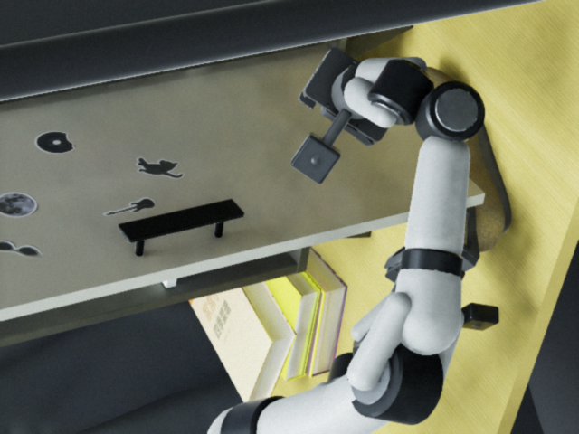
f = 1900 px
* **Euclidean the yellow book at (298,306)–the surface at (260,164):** 0.6 metres
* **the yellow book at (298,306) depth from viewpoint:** 2.8 metres
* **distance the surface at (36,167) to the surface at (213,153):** 0.2 metres
